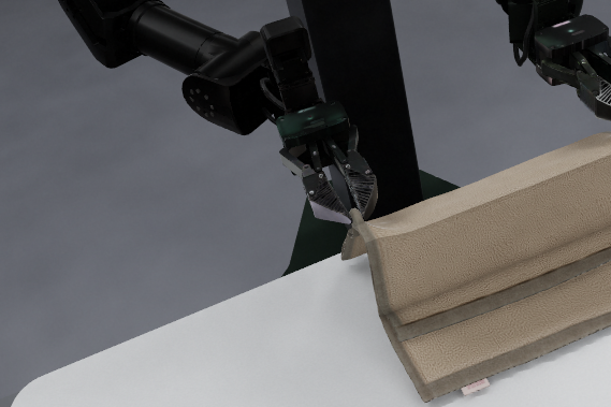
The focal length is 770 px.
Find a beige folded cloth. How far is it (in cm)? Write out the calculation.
Location: (584, 264)
Edges: (495, 173), (558, 348)
Size in pixels = sqrt((558 - 495)**2 + (348 - 173)**2) = 186 px
Actual size ~ 19.4 cm
Depth = focal length * actual size / size in pixels = 770 * 19.4 / 186 = 80.3 cm
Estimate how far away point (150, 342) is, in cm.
91.0
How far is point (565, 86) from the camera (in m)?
2.548
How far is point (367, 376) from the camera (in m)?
0.808
